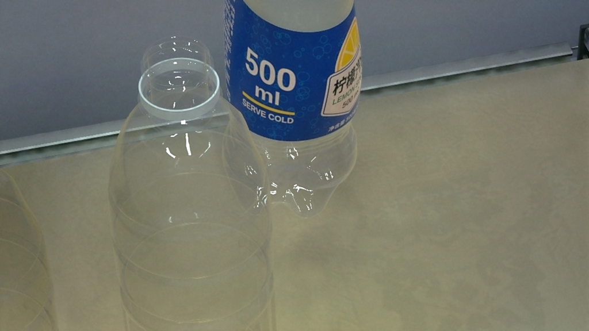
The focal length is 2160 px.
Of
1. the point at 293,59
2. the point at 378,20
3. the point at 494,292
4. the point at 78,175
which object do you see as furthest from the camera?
the point at 378,20

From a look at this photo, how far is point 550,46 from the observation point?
1.15m

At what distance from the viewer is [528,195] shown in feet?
3.41

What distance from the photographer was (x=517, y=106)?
3.565ft

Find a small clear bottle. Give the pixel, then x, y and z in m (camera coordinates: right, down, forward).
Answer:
(188, 206), at (-0.040, 0.016, 0.818)

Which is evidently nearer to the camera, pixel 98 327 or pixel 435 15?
pixel 98 327

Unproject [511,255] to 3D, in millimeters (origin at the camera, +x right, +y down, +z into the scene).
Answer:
(101, 42, 1011)

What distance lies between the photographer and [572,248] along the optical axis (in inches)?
39.90

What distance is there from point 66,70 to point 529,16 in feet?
0.83

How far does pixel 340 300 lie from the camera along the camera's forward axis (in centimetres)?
99.4

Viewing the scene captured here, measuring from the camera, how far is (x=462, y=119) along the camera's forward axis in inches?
42.54

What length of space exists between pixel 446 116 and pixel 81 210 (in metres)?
0.19

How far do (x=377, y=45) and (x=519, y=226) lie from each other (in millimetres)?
177

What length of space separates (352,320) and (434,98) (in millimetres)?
156

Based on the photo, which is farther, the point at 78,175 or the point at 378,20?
the point at 378,20

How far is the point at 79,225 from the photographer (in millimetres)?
1035

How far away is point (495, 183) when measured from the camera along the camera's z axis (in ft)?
3.43

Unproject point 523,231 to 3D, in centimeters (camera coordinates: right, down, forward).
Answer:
(10.8, 3.1, 102.2)
